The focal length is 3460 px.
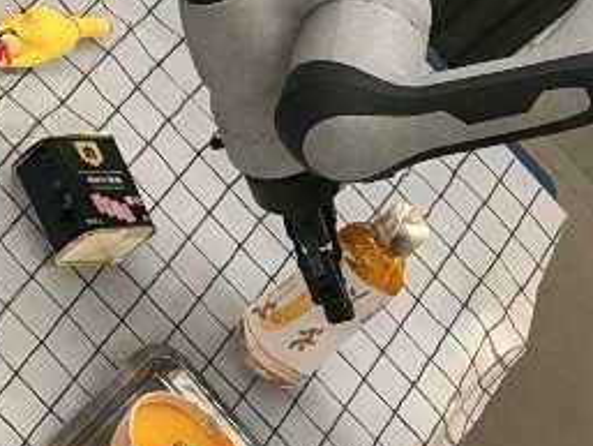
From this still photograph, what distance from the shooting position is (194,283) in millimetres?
2792

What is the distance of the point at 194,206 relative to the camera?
112.16 inches

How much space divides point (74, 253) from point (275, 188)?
0.170 meters

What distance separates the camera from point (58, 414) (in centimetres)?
258.7

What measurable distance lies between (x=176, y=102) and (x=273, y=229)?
134 mm

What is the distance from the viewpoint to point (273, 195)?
263.0 centimetres

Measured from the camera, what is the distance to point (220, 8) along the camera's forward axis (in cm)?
249.8

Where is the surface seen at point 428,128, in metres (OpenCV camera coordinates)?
(0.093, -0.067, 2.449)

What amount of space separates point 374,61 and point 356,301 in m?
0.317

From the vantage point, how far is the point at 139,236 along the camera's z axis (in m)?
2.713

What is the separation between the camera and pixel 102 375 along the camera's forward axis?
264.9 centimetres

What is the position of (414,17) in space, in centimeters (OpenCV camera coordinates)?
(8.6, -14.9, 251.6)

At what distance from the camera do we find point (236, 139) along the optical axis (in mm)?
2589
